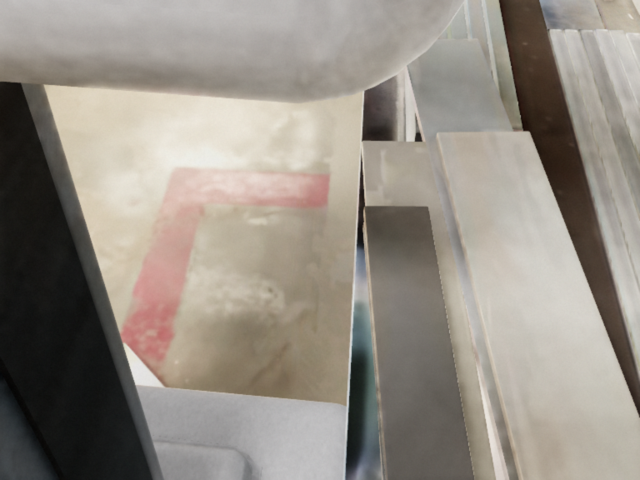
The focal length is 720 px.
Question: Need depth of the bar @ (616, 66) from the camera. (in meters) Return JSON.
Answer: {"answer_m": 0.446}

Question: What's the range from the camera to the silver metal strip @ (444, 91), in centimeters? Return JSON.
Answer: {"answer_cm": 39.8}

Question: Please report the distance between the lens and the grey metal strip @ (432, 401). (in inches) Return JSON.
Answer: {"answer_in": 10.0}

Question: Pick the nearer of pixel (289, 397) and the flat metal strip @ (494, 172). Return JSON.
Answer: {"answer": "flat metal strip @ (494, 172)"}

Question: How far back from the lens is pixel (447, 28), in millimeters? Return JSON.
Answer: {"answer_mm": 469}

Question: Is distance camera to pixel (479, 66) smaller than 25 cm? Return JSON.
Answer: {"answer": false}

